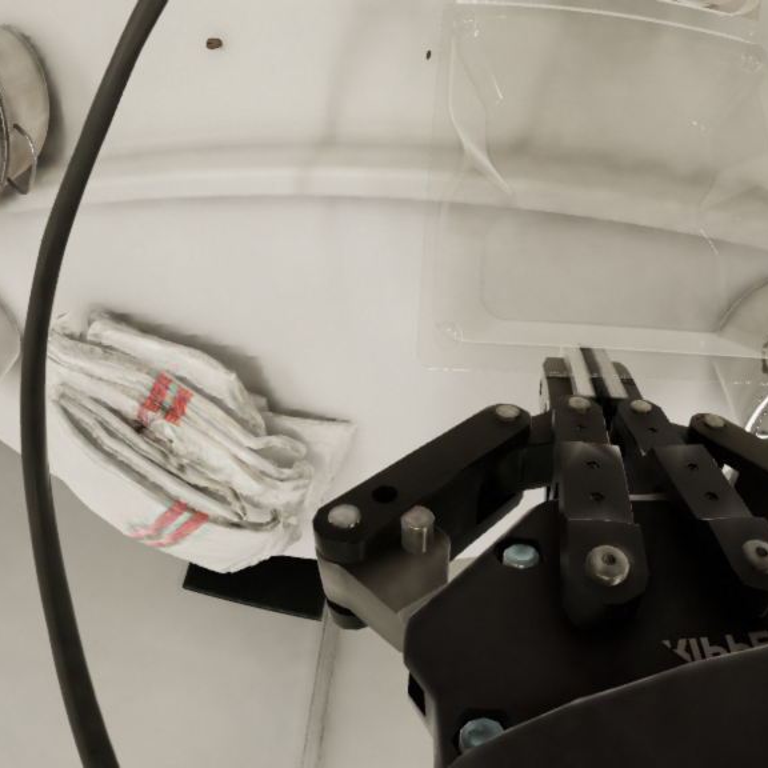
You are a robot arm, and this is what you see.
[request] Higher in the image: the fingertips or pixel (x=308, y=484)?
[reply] the fingertips
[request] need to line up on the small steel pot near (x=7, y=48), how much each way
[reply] left: 24.7 centimetres and up: 14.7 centimetres
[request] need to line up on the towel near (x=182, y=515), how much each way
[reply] left: 20.8 centimetres and down: 12.2 centimetres
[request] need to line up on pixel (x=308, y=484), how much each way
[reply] left: 13.9 centimetres and down: 12.8 centimetres
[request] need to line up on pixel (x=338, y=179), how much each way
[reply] left: 8.8 centimetres and up: 5.8 centimetres
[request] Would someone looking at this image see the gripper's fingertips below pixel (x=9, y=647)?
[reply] no
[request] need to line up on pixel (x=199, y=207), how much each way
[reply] left: 17.3 centimetres and up: 4.7 centimetres
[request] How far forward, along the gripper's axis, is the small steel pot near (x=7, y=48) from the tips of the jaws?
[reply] ~3.3 centimetres
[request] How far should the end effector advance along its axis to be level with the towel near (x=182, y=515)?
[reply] ~4.6 centimetres
